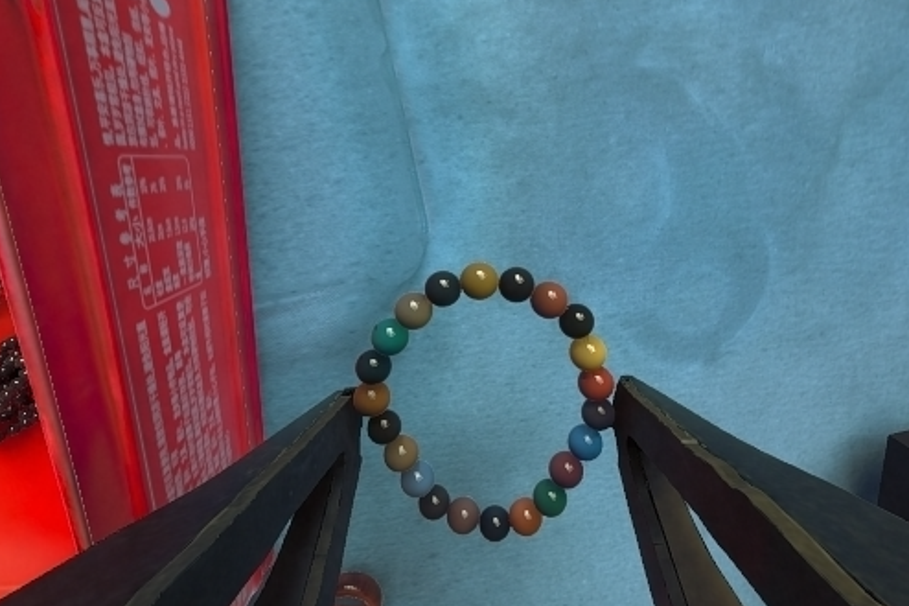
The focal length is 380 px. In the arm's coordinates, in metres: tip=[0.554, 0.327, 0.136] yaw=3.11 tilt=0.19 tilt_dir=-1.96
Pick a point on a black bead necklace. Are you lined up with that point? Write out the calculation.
Black bead necklace: at (15, 393)
Where the gripper would land: (474, 317)
Error right in the picture ~ -0.144 m
Error up in the picture ~ -0.009 m
Picture right, in the arm's axes = (cos(yaw), sin(yaw)) = (cos(3.11), sin(3.11)) = (-1.000, 0.032)
Picture up, in the arm's axes = (-sin(yaw), cos(yaw)) = (-0.032, -1.000)
Move = error right * picture right + error up * picture up = -0.144 * (-1.000, 0.032) + (-0.009) * (-0.032, -1.000) = (0.144, 0.004) m
Target = tip + move = (0.554, 0.327) + (0.144, 0.004) = (0.698, 0.331) m
Length of the move = sqrt(0.144**2 + 0.004**2) = 0.144 m
Lined up (within 0.02 m)? 0.144 >= 0.02, so no
